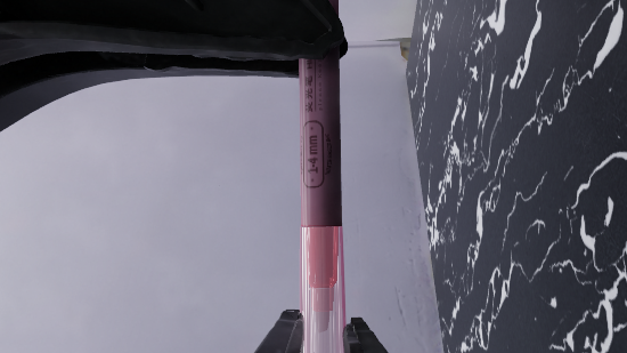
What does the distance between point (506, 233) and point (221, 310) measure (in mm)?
305

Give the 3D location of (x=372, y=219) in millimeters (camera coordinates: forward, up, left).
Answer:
(580, -47, -64)

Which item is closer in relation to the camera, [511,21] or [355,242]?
[511,21]

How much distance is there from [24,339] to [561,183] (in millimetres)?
495

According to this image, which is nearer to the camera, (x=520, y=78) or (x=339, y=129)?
(x=339, y=129)

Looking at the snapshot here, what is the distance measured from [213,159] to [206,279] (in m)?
0.153

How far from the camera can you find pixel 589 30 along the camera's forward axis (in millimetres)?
215

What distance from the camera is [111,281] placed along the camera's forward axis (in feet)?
1.768

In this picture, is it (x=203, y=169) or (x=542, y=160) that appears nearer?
(x=542, y=160)

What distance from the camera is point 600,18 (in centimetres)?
20.7

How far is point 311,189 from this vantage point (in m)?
0.138

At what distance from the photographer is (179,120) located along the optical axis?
664 millimetres

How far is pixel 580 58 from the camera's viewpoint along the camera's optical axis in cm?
22.3

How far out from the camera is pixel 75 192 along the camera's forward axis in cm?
60.3

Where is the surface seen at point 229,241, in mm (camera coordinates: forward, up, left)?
(564, -69, 89)

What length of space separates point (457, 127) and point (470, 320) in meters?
0.150

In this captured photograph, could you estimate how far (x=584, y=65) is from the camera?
0.721 feet
